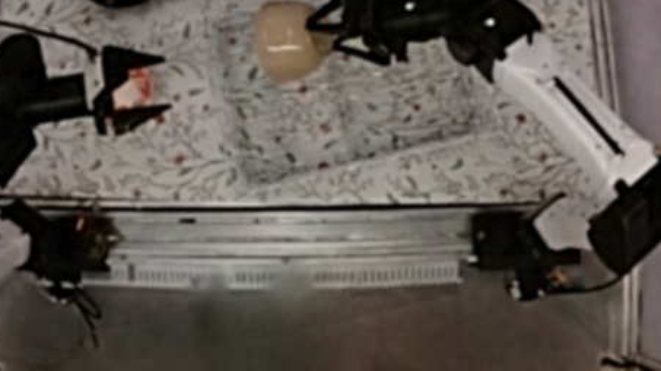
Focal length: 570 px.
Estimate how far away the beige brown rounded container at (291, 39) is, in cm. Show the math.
Real span: about 11.2 cm
Edge pixels: (268, 0), (311, 74)
Span in pixels = sqrt((311 - 268)^2 + (74 - 0)^2) = 86 px
Depth = focal length * real span / span in pixels = 570 * 11.2 / 86 = 74.2 cm
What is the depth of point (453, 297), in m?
0.903
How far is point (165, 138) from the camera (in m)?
0.907
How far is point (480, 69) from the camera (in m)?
0.590
